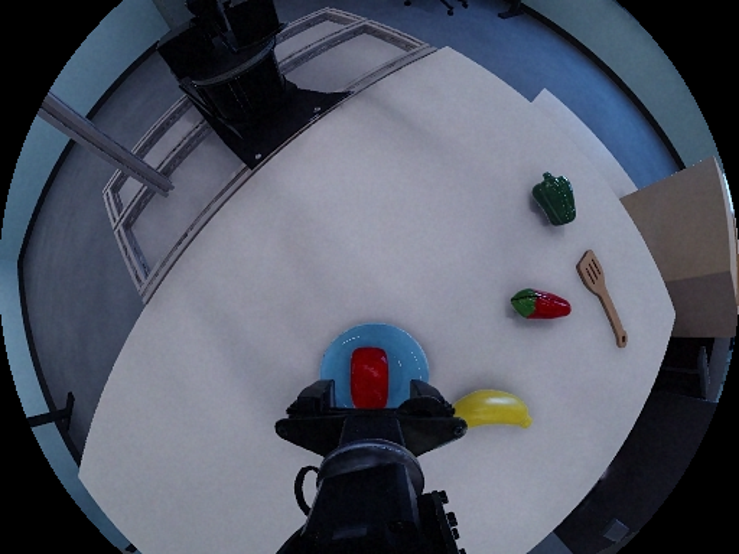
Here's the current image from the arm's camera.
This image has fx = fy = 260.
[INFO] the yellow banana @ x=494, y=410 distance from viewpoint: 17.9 cm
[INFO] the point at x=572, y=472 distance from viewpoint: 19.2 cm
[INFO] the red chili pepper @ x=540, y=306 distance from viewpoint: 19.3 cm
